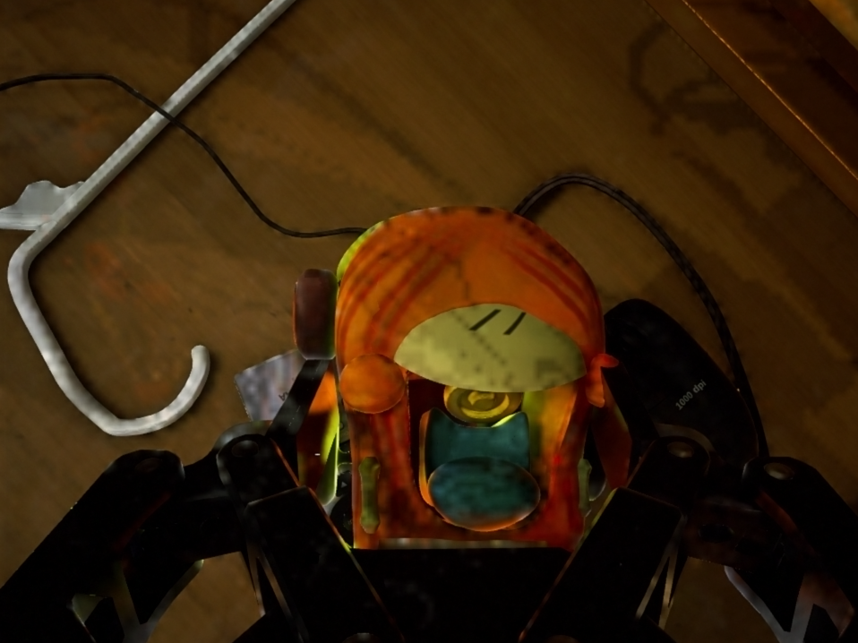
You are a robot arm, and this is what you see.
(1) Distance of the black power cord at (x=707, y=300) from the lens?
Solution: 33.3 cm
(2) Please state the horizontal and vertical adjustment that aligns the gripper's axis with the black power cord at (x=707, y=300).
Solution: Right 13.0 cm / down 4.0 cm
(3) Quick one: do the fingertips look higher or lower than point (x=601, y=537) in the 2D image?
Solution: Higher
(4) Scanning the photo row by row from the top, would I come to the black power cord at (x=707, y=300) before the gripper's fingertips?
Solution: Yes
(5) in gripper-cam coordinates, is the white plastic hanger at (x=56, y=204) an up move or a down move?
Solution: Up
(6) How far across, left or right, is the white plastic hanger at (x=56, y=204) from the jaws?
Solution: Left 17.8 cm
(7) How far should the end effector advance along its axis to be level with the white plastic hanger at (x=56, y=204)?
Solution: 11.7 cm
